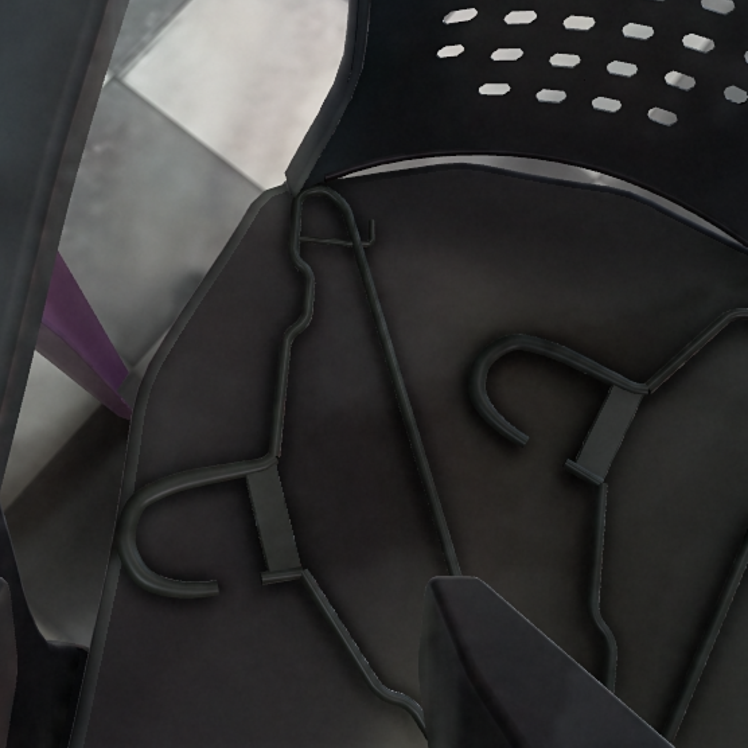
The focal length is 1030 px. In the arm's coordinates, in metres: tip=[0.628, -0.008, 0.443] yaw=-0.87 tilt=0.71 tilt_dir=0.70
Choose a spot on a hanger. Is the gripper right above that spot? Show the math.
Hanger: pixel (272, 511)
Spot straight below the gripper: (228, 648)
Gap right in the image: about 0.022 m
Gap up in the image: about 0.066 m
Image right, in the arm's axes = (cos(yaw), sin(yaw)) = (cos(-0.87), sin(-0.87)) = (0.645, -0.764)
Image up, in the arm's axes = (-sin(yaw), cos(yaw)) = (0.764, 0.645)
Move = gap right * image right + gap up * image up = 0.022 * (0.645, -0.764) + 0.066 * (0.764, 0.645) = (0.065, 0.026) m
Goal = tip + move = (0.628, -0.008) + (0.065, 0.026) = (0.693, 0.018) m
Length of the move = sqrt(0.065^2 + 0.026^2) = 0.070 m
Lined up (within 0.02 m)? 0.070 >= 0.02, so no
